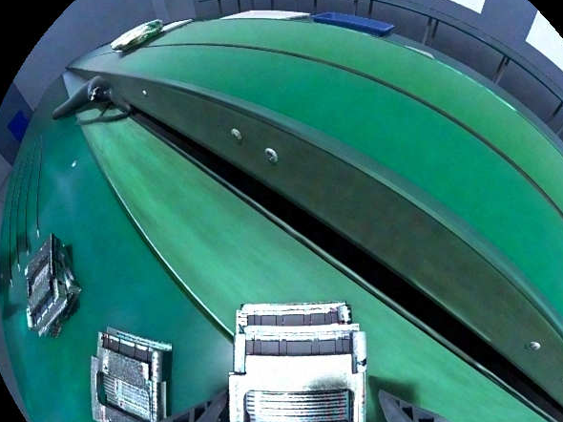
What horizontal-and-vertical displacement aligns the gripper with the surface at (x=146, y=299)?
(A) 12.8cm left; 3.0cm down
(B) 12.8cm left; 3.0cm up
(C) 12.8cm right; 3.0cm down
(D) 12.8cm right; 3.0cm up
(B)
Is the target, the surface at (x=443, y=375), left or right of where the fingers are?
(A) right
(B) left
(A)
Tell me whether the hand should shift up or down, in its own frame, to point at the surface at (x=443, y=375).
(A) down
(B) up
(A)
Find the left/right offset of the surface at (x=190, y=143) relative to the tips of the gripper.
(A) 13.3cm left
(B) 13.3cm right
(A)
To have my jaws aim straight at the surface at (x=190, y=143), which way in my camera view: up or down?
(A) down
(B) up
(B)
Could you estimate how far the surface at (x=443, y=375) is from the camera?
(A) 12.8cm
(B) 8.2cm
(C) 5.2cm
(A)
